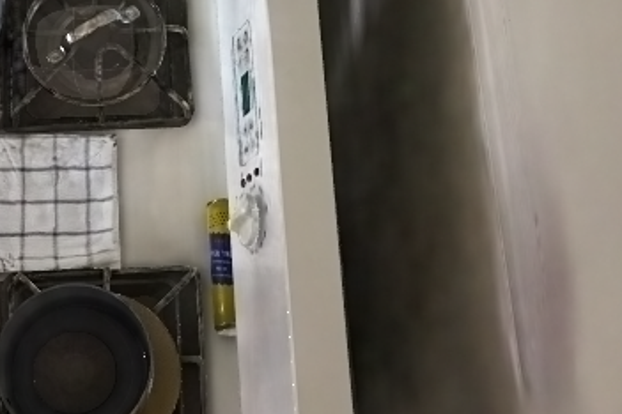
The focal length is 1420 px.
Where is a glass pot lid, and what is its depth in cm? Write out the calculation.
Position in the image: (107, 20)
Opposite edges: (21, 38), (166, 38)
Size in pixels = 166 - 21 = 145 px
Real size ≈ 16.9 cm
Depth = focal length × real size / size in pixels = 1420 × 16.9 / 145 = 165.5 cm
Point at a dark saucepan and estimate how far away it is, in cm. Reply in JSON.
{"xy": [133, 381], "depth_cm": 153.3}
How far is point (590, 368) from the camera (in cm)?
112.0
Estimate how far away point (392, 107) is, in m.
1.921
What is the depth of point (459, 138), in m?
1.529
